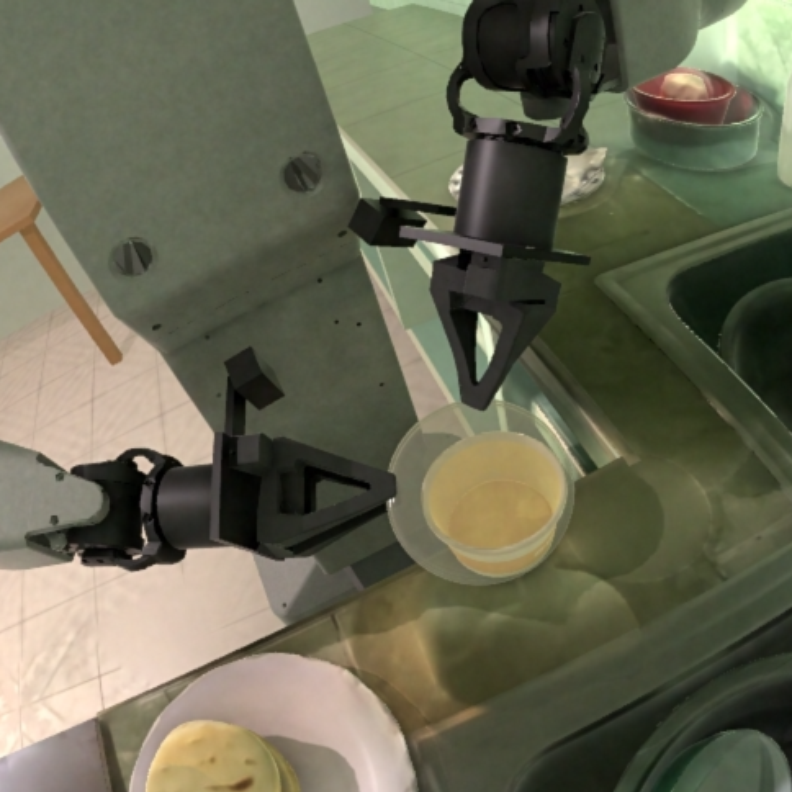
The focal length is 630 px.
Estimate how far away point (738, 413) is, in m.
0.495
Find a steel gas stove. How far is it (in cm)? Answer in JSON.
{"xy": [48, 786], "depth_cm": 43.3}
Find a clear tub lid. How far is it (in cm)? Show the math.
Pixel: (491, 486)
Endpoints: (397, 492), (573, 492)
Apparent size = 573 - 397 = 176 px
Real size ~ 10.7 cm
Distance from the camera = focal length * real size / apparent size = 630 * 10.7 / 176 = 38.3 cm
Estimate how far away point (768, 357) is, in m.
0.671
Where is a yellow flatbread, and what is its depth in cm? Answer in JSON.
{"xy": [216, 778], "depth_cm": 36.5}
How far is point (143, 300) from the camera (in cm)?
37.8
